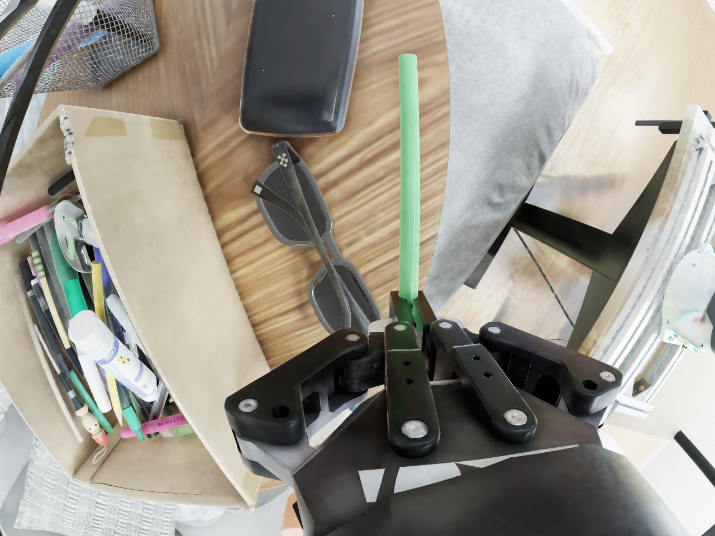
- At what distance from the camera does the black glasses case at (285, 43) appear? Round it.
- About 6in
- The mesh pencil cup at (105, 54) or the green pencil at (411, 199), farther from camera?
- The mesh pencil cup
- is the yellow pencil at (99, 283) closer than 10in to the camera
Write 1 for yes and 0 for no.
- 1
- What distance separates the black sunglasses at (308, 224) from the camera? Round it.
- About 7in
